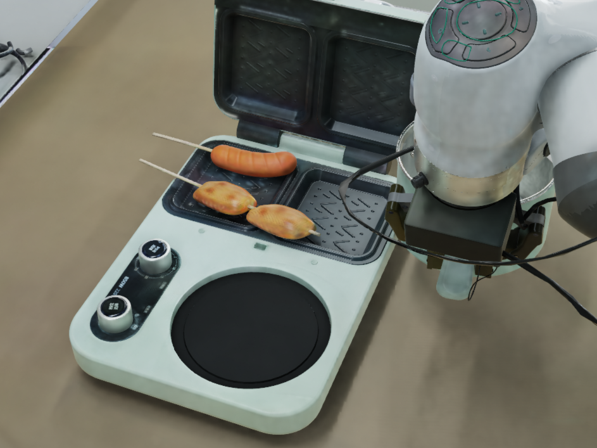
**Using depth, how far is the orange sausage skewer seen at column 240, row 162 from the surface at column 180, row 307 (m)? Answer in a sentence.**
A string stretched from the orange sausage skewer seen at column 240, row 162 to the surface at column 180, row 307 would measure 0.205 metres.

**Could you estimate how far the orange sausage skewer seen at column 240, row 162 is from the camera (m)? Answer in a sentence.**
The camera's distance to the orange sausage skewer seen at column 240, row 162 comes out to 1.177 metres.

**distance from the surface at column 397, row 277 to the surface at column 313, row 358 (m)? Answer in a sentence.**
The Euclidean distance from the surface at column 397, row 277 to the surface at column 313, row 358 measures 0.183 metres.

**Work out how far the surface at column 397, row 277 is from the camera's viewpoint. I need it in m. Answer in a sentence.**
The depth of the surface at column 397, row 277 is 1.144 metres.

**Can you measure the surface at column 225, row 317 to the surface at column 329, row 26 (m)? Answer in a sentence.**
From the surface at column 225, row 317 to the surface at column 329, row 26 it is 0.331 metres.

